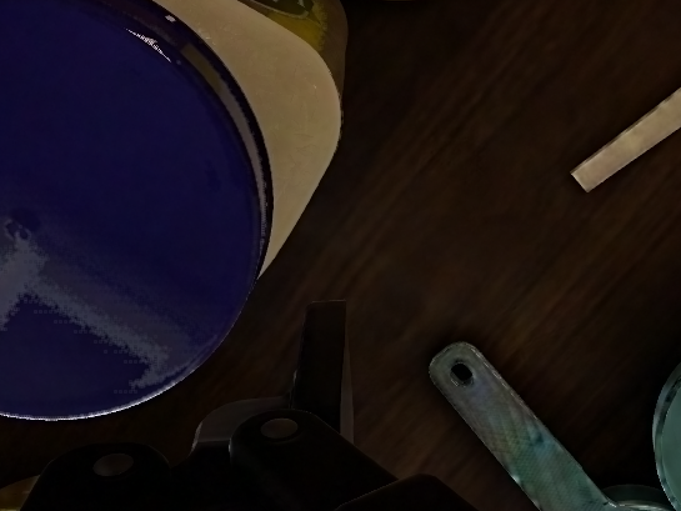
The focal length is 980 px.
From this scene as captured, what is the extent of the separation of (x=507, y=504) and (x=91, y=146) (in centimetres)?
27.9

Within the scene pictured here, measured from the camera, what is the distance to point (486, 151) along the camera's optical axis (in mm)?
344

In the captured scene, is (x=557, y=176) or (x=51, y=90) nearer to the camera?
(x=51, y=90)

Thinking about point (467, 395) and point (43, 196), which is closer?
point (43, 196)

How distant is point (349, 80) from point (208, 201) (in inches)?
6.22

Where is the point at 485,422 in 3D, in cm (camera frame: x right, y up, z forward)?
(5.5, -6.3, 37.1)

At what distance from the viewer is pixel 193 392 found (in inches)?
15.19

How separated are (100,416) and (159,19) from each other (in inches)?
9.49

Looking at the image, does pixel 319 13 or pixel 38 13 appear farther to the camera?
pixel 319 13

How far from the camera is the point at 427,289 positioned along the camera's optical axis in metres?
0.366

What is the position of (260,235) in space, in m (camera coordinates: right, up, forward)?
(-0.016, 0.004, 0.192)

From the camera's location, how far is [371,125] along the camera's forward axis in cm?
34.1

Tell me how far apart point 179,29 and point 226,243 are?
0.042m

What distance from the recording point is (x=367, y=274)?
364mm

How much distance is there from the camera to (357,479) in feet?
0.336

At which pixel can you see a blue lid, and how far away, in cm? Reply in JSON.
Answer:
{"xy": [59, 141], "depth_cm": 18.2}

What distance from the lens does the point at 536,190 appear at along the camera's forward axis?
34.9 centimetres

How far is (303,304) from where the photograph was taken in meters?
0.369
